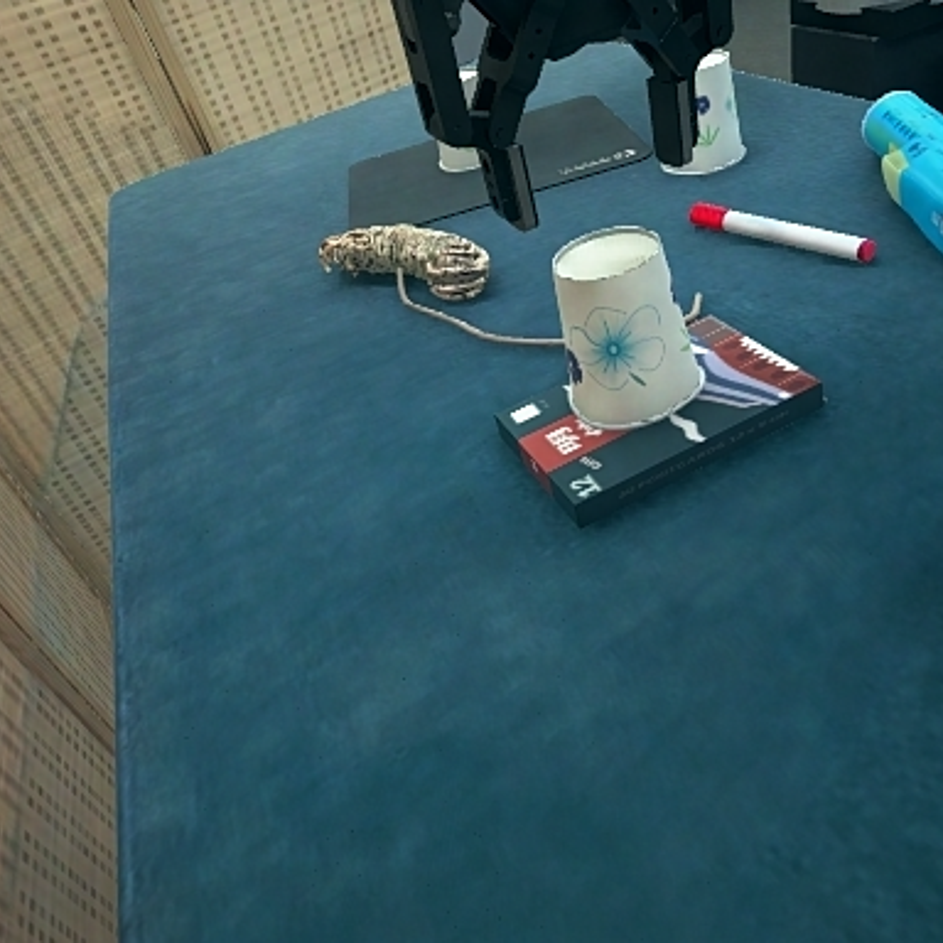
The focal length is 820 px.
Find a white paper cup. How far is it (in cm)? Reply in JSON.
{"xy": [656, 372], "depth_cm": 40.8}
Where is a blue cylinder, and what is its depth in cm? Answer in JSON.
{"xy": [914, 141], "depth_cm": 55.3}
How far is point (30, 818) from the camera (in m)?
0.81
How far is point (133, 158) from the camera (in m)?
1.25
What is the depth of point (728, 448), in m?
0.41
